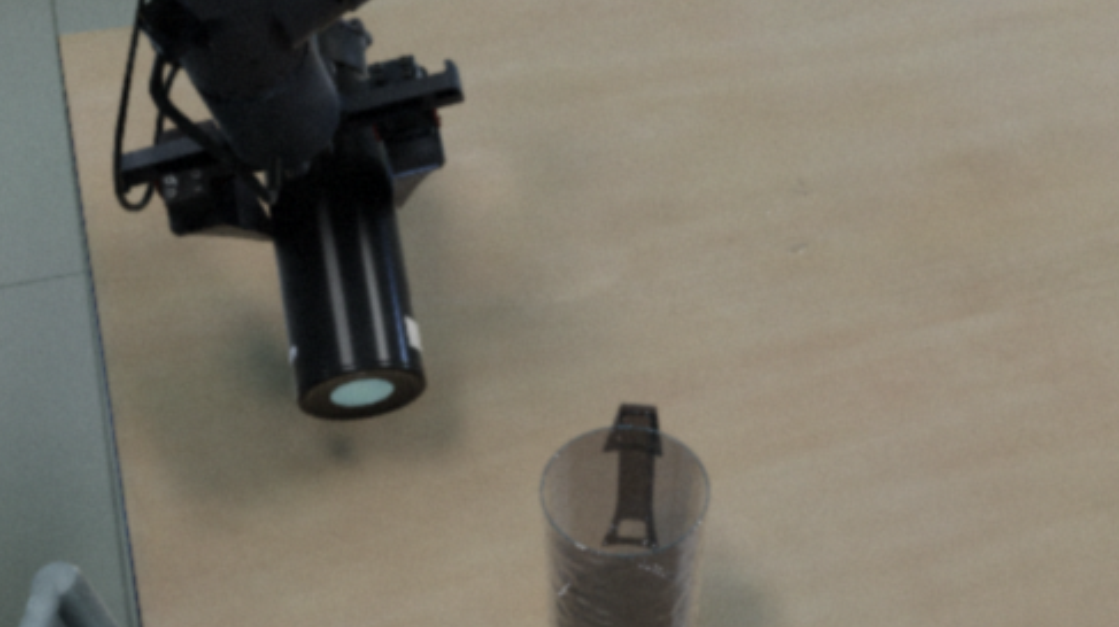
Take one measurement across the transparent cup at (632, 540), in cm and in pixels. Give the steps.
Actual span ≈ 7.3 cm
Opposite edges: (542, 540), (704, 540)
Span in the image = 704 - 542 = 162 px
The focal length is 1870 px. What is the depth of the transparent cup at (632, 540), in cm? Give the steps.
Distance = focal length * actual span / span in the image = 1870 * 7.3 / 162 = 84.3 cm
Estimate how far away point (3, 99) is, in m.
2.346
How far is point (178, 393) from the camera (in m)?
1.007
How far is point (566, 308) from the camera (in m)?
1.067
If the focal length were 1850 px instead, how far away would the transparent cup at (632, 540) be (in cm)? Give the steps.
Distance = focal length * actual span / span in the image = 1850 * 7.3 / 162 = 83.4 cm
